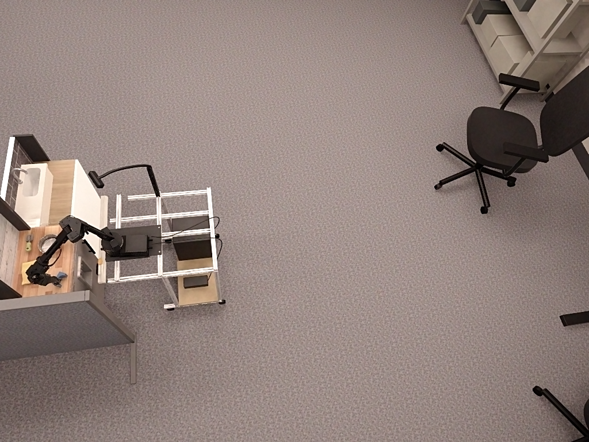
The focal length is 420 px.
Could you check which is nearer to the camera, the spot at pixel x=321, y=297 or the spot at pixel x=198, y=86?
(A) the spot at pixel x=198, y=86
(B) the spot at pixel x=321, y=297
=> B
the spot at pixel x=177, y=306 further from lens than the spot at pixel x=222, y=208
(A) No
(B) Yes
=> A
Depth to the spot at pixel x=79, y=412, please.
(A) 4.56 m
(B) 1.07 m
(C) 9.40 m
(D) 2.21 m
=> D
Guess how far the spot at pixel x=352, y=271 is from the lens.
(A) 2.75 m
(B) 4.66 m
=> A
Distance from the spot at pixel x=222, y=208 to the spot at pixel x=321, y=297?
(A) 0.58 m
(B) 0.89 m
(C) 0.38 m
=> B
